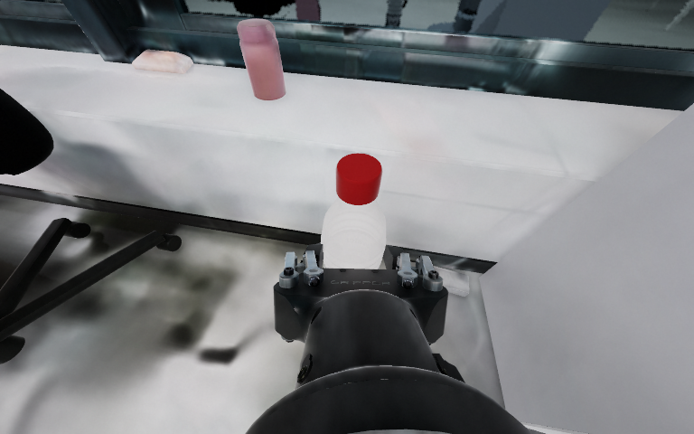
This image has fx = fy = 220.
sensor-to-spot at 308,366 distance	2.5 in.
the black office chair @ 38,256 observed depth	21.9 in.
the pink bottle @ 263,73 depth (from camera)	18.0 in.
